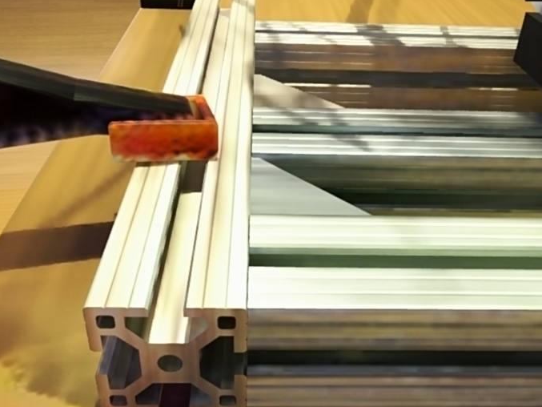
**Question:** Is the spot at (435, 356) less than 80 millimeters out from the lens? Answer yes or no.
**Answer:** No

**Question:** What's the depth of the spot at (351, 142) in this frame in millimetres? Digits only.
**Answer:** 204

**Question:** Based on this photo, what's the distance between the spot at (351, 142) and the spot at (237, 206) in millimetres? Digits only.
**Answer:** 57

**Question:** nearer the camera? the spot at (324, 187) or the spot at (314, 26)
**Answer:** spot at (324, 187)

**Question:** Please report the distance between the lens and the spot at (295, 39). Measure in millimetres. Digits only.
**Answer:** 297

